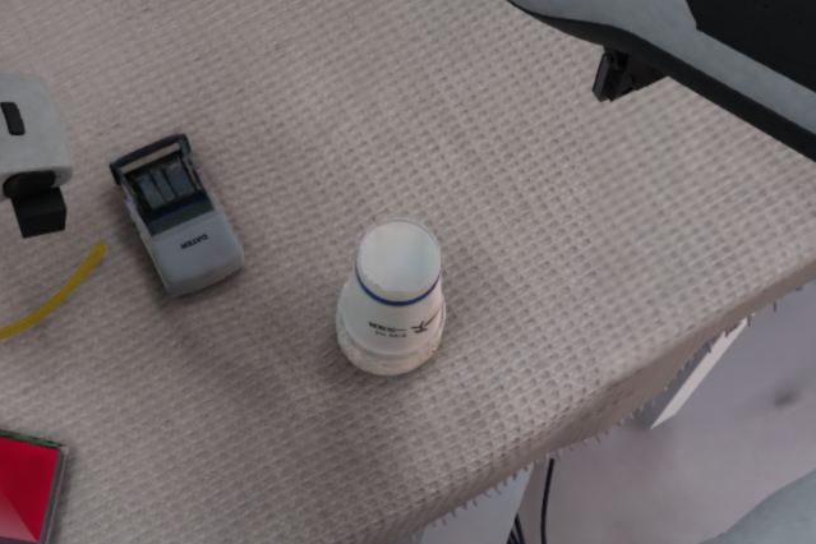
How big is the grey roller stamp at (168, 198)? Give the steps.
Physical span ≈ 10.9 cm
Opposite edges: (143, 147), (211, 283)
Span in the image = √((211 - 143)² + (283 - 147)²) = 152 px
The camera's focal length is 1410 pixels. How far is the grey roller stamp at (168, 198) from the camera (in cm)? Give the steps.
Distance = focal length × physical span / span in the image = 1410 × 10.9 / 152 = 101.1 cm
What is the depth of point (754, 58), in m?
0.393
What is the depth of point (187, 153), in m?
1.009
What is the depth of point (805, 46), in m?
0.375
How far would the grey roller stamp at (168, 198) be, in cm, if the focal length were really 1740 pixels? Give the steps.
Distance = focal length × physical span / span in the image = 1740 × 10.9 / 152 = 124.8 cm
